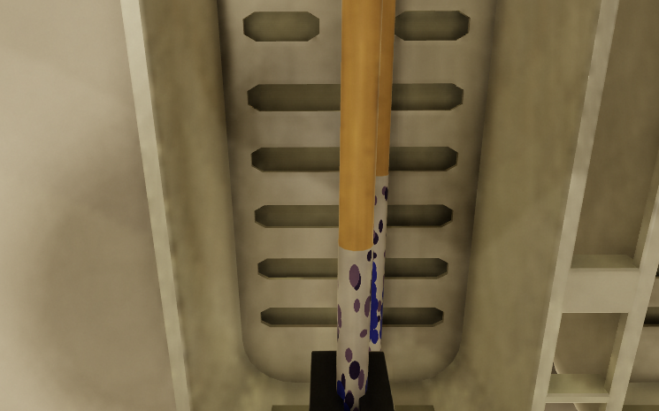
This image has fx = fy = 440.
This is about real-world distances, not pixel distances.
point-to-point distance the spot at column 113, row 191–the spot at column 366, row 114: 4 inches.
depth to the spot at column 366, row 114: 3 inches.
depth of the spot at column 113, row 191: 6 inches.
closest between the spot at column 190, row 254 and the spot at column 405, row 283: The spot at column 190, row 254.
